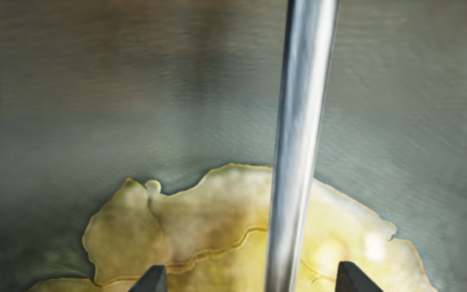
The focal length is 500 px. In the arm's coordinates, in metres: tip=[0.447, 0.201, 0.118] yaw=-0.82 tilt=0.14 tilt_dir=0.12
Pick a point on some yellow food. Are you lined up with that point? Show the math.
Yellow food: pixel (133, 238)
Going straight down, the gripper lands at: (231, 162)
Offset right in the image ≈ -0.037 m
Offset up in the image ≈ -0.031 m
Image right, in the arm's axes = (cos(yaw), sin(yaw)) = (cos(-0.82), sin(-0.82)) = (0.682, -0.731)
Image up, in the arm's axes = (-sin(yaw), cos(yaw)) = (0.731, 0.682)
Move = offset right × image right + offset up × image up = -0.037 × (0.682, -0.731) + (-0.031) × (0.731, 0.682) = (-0.048, 0.006) m
New position = tip + move = (0.447, 0.201) + (-0.048, 0.006) = (0.399, 0.207) m
Distance to move = √((-0.048)² + 0.006²) = 0.048 m
Lined up (within 0.02 m)? 0.048 ≥ 0.02, so no
